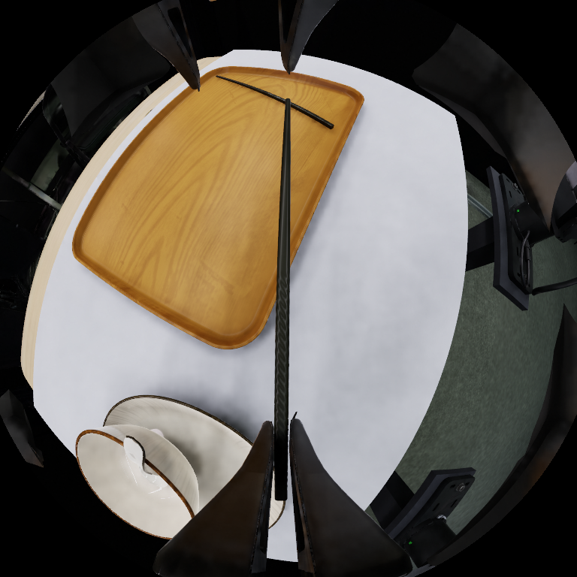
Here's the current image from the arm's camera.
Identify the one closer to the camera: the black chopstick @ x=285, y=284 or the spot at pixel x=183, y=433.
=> the black chopstick @ x=285, y=284
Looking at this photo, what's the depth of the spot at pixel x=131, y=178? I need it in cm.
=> 18.9 centimeters
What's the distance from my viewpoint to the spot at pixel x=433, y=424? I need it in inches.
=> 28.6 inches
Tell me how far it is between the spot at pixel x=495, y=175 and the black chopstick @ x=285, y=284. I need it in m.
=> 0.411 meters
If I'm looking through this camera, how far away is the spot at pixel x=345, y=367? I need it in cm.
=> 16.8 centimeters
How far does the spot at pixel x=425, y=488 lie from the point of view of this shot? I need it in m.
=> 0.138 meters
